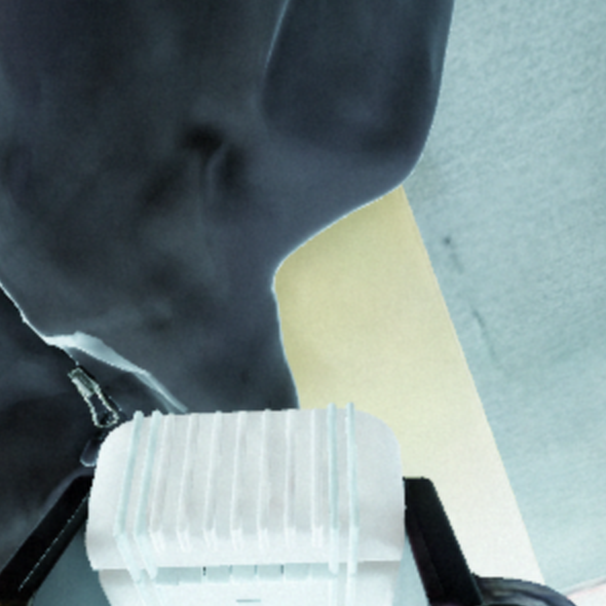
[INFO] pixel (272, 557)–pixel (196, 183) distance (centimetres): 14.9
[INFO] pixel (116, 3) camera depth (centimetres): 20.6
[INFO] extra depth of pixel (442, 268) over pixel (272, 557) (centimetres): 98.7
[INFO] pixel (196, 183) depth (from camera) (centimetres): 21.3
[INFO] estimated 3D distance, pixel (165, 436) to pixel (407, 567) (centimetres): 3.9
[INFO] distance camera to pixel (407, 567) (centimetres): 8.2
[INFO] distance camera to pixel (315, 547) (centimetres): 8.3
